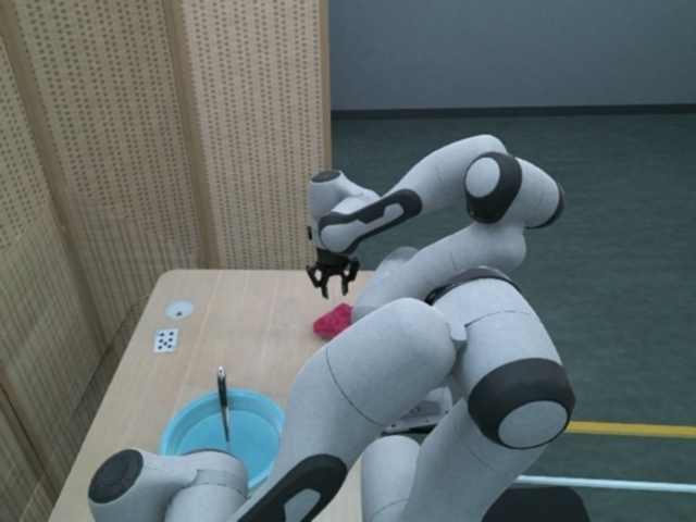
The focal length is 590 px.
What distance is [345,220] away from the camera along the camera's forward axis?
1218 millimetres

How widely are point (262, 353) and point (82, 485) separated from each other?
51.4 centimetres

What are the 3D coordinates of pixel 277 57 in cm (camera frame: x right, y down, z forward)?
(-23.8, -69.2, 200.9)

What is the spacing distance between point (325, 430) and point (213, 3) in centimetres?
167.1

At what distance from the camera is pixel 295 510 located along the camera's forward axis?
59.7cm

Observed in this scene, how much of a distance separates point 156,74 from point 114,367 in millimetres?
1060

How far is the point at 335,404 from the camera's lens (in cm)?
59.3

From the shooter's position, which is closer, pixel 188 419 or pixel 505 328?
pixel 505 328

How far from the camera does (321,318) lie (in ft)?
5.39

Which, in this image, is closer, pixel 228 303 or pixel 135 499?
pixel 135 499

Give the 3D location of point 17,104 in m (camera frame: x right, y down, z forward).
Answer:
(-0.884, -0.418, 1.585)

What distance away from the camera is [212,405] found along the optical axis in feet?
4.37

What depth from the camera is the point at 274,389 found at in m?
1.47

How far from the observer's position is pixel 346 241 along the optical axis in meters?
1.24

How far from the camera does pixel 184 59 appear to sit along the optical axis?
1.95m

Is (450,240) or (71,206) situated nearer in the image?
(450,240)

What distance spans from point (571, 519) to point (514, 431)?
1465mm
